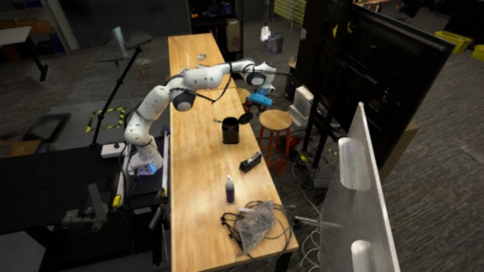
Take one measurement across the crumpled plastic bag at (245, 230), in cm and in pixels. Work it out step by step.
Physical span ≈ 23.5 cm
Endpoints: (229, 236), (275, 221)
Span in pixels = √((275 - 229)² + (236 - 221)²) = 48 px
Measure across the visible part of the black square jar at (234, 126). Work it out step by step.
Physical span ≈ 18.2 cm
Endpoints: (233, 117), (238, 143)
Span in pixels = √((238 - 233)² + (143 - 117)²) = 26 px
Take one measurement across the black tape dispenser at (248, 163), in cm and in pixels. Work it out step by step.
Physical span ≈ 16.7 cm
Endpoints: (240, 170), (261, 154)
Span in pixels = √((261 - 240)² + (170 - 154)²) = 26 px
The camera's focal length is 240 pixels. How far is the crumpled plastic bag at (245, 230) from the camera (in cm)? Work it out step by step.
Depth = focal length × physical span / span in pixels = 240 × 23.5 / 48 = 117.5 cm
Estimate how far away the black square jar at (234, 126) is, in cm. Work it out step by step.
Depth = focal length × physical span / span in pixels = 240 × 18.2 / 26 = 168.0 cm
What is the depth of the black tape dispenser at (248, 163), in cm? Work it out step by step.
Depth = focal length × physical span / span in pixels = 240 × 16.7 / 26 = 154.2 cm
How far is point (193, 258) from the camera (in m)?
1.100
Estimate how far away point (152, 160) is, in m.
1.475
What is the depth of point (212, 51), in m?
2.855
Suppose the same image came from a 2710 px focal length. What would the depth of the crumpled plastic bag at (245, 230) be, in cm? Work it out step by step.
Depth = focal length × physical span / span in pixels = 2710 × 23.5 / 48 = 1326.8 cm
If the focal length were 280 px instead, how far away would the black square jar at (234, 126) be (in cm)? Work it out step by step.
Depth = focal length × physical span / span in pixels = 280 × 18.2 / 26 = 196.0 cm
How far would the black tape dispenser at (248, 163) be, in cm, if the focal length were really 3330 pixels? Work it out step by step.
Depth = focal length × physical span / span in pixels = 3330 × 16.7 / 26 = 2138.9 cm
